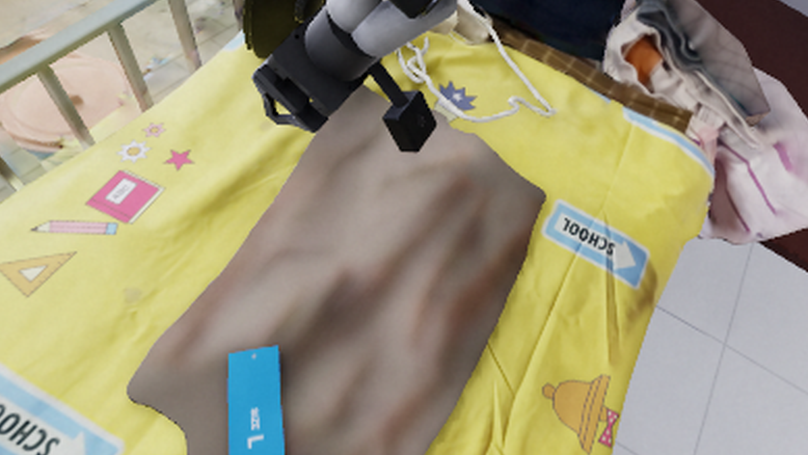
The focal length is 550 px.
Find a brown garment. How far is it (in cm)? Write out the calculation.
Position in the image: (406, 314)
Edges: (239, 248), (452, 413)
Size in the image = sqrt((452 - 239)**2 + (413 - 248)**2) = 269 px
Physical size ~ 26.9 cm
Distance = focal length * physical size / size in the image = 550 * 26.9 / 269 = 55.0 cm
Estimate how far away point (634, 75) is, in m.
0.845
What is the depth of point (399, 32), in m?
0.422
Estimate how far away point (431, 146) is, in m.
0.691
